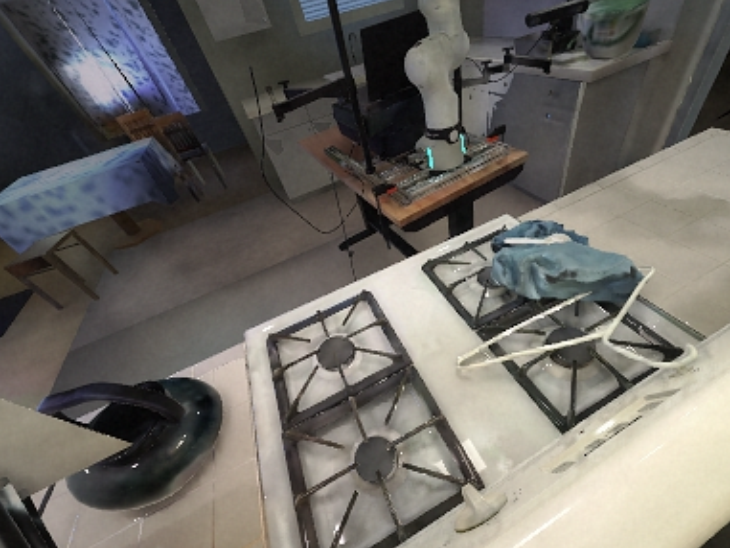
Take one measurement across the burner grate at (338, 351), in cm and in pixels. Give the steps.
Actual size ≈ 25.9 cm
Edge pixels: (274, 384), (390, 325)
Size in the image = √((390 - 274)² + (384 - 325)²) = 130 px
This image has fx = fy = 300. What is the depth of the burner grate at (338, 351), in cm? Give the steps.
Distance = focal length · actual size / size in the image = 300 · 25.9 / 130 = 59.8 cm
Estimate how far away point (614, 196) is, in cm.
82.8
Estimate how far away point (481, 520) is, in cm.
24.2
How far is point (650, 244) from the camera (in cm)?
68.2
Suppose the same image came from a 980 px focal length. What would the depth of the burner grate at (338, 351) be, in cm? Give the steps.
Distance = focal length · actual size / size in the image = 980 · 25.9 / 130 = 195.2 cm
